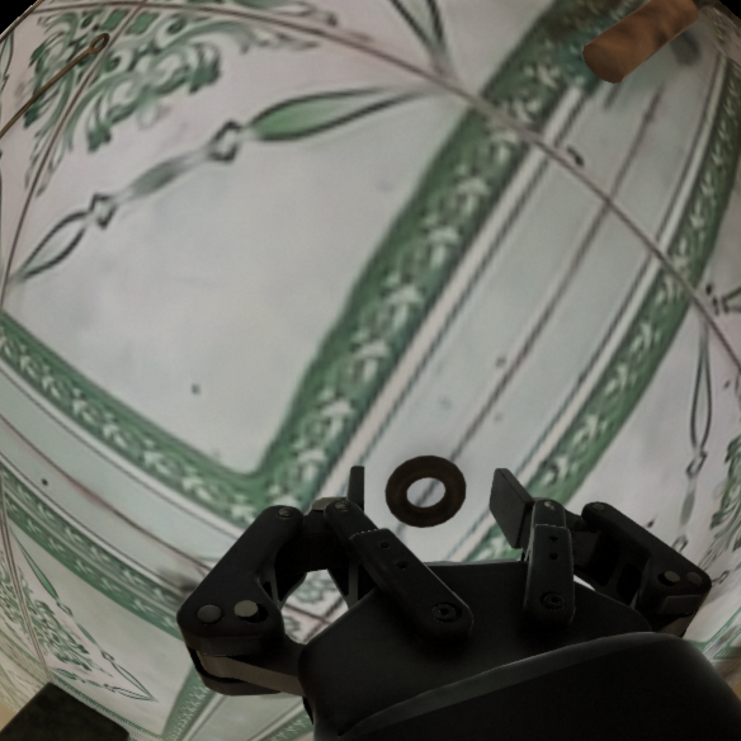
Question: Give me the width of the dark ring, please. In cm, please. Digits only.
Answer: 3.9

